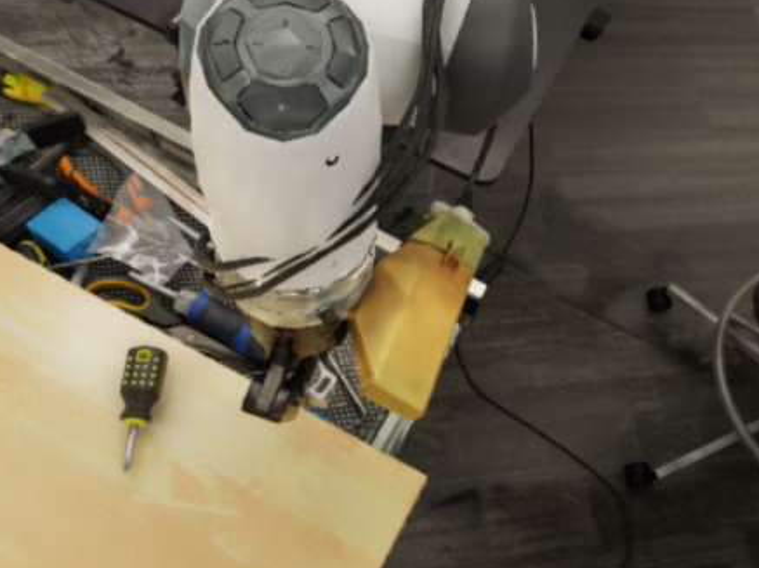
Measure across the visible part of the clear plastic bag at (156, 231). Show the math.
Actual span ≈ 8.8 cm
Opposite edges: (111, 208), (192, 250)
Span in the image = √((192 − 111)² + (250 − 208)²) = 91 px
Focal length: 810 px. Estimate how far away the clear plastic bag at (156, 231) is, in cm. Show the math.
Distance = focal length × actual span / span in the image = 810 × 8.8 / 91 = 78.3 cm
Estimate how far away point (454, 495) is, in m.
1.51
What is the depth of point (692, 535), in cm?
155.3
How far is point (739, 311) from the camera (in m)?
1.82
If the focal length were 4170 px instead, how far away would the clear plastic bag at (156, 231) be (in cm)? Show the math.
Distance = focal length × actual span / span in the image = 4170 × 8.8 / 91 = 403.3 cm
